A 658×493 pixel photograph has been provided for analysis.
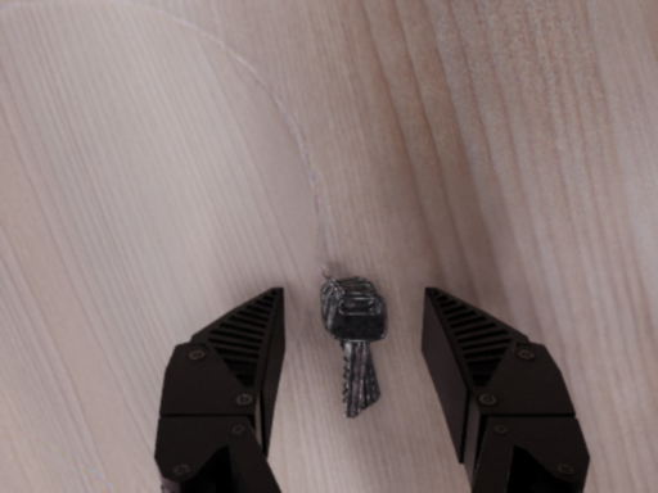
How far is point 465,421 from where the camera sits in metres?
0.145

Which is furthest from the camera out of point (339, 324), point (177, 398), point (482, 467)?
point (339, 324)

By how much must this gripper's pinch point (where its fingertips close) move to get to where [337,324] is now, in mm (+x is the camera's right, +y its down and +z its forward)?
(-6, 3, -7)

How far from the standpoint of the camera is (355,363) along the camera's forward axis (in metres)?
0.208

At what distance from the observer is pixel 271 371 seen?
0.166m

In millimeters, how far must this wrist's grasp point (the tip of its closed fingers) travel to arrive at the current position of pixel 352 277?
15

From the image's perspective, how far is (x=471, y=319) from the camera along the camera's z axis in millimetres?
179

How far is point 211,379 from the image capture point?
0.147m

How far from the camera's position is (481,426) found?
13.4 cm

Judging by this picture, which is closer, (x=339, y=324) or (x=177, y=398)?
(x=177, y=398)

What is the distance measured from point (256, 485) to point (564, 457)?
2.67 inches

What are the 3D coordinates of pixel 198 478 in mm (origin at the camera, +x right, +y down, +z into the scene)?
(-28, 50, 115)

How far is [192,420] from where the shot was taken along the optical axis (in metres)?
0.130

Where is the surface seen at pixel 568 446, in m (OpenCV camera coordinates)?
(0.055, 0.046, 0.122)

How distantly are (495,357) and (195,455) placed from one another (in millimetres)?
88

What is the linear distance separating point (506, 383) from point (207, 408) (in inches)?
3.14

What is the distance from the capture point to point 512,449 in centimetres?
12.0

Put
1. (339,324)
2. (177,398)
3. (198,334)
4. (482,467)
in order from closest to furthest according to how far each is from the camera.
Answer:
(482,467)
(177,398)
(198,334)
(339,324)

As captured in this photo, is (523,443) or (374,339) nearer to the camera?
(523,443)

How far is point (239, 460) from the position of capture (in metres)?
0.116

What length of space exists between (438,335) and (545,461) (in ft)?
0.213

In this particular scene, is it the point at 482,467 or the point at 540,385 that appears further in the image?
the point at 540,385

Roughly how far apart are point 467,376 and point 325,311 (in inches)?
2.78

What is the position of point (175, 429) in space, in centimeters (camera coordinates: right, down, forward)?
(-3.7, 4.4, 12.7)

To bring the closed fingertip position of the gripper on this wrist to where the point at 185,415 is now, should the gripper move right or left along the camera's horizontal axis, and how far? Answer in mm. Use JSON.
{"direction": "left", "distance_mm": 45}
